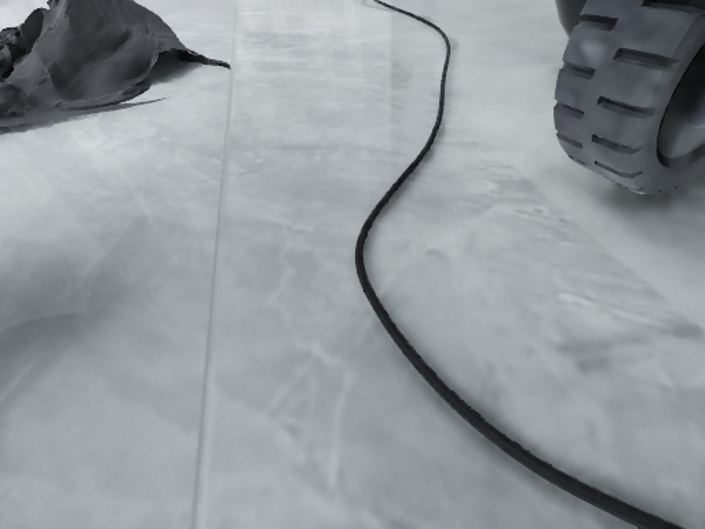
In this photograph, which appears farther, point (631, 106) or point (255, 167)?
point (255, 167)

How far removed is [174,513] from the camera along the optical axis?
0.135m

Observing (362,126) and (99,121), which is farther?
(99,121)

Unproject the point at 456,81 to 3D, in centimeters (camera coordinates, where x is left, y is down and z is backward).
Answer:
(-12.4, -21.8, -42.4)

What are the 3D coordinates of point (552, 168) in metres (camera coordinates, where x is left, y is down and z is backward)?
(-0.160, -0.076, -0.283)

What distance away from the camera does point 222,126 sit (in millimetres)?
378

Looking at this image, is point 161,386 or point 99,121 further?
point 99,121

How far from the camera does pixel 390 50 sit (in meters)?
0.528

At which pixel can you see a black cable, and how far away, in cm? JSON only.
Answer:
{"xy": [556, 475], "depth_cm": 12.3}

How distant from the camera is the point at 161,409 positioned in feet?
0.539

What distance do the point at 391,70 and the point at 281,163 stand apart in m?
0.250

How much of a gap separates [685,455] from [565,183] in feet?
0.622

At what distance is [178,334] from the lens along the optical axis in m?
0.193

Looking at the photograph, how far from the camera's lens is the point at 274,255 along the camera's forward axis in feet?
0.762

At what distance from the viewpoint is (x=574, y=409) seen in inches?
6.02

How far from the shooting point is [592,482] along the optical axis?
0.439 feet

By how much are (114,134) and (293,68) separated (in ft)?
0.817

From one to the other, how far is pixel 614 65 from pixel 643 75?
0.014m
